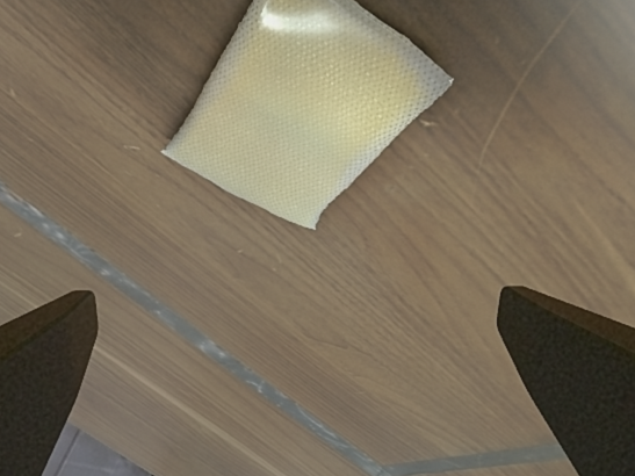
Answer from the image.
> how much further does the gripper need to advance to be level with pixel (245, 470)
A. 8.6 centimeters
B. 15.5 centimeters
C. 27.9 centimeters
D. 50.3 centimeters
C
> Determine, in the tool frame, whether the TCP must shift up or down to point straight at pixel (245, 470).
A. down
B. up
A
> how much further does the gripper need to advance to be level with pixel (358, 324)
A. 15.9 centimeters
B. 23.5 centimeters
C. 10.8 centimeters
A
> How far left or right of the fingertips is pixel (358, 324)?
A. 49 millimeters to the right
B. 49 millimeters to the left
A
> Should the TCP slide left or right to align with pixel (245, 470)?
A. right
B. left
B
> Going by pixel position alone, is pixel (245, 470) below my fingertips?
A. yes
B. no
A
